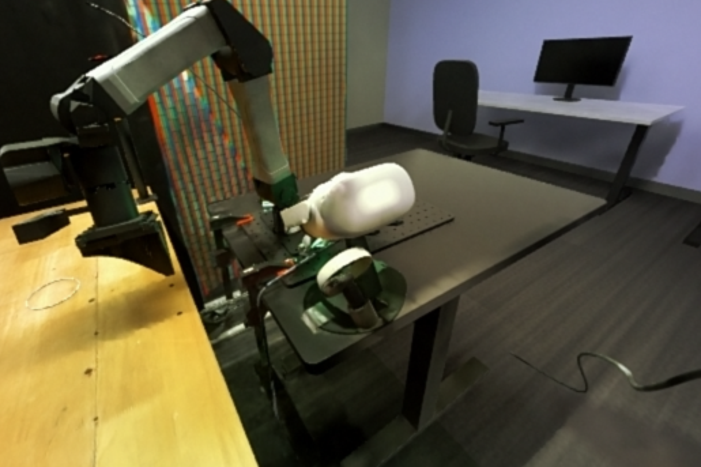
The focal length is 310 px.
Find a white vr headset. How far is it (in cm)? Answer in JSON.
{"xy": [353, 210], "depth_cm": 41.7}
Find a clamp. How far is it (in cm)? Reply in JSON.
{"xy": [252, 282], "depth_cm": 55.3}
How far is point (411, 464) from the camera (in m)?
1.016
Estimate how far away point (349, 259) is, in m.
0.415
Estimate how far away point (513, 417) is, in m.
1.130
